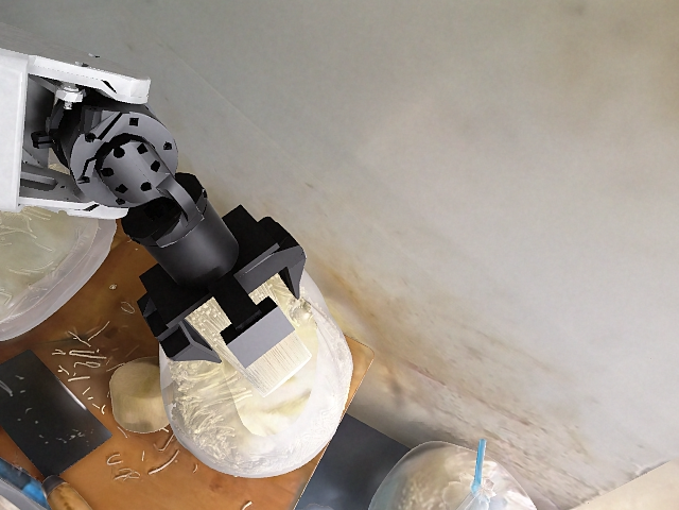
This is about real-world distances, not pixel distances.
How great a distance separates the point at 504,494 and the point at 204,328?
50.6cm

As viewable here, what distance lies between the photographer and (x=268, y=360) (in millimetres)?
511

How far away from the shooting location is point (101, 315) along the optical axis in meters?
0.725

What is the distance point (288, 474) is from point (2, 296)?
414 millimetres

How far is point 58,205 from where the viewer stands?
314 millimetres

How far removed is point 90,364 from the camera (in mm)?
677

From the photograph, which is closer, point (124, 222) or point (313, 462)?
point (124, 222)

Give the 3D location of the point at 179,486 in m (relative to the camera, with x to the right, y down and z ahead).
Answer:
(-0.186, 0.269, 0.603)

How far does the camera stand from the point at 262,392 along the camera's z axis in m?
0.522

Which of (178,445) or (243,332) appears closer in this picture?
(243,332)

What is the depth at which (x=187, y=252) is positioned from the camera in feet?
1.191

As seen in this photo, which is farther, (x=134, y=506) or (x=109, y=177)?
(x=134, y=506)

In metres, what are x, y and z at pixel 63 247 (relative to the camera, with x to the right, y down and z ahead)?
(-0.373, -0.011, 0.700)

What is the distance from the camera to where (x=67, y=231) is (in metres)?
0.711

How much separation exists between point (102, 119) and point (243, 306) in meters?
0.143

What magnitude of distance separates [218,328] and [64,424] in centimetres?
26.4

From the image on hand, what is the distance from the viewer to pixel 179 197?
31.9 cm
